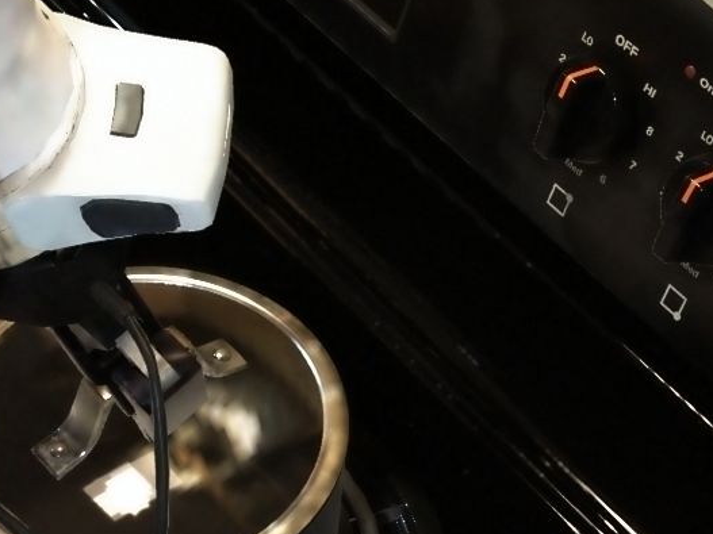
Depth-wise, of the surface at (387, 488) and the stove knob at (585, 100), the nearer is the stove knob at (585, 100).
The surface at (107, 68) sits 75.3 centimetres from the camera.
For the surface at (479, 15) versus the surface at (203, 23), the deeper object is the surface at (203, 23).
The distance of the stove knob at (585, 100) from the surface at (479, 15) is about 8.5 centimetres.
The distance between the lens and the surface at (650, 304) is 97.4 centimetres.
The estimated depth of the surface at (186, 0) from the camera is 124.6 centimetres.
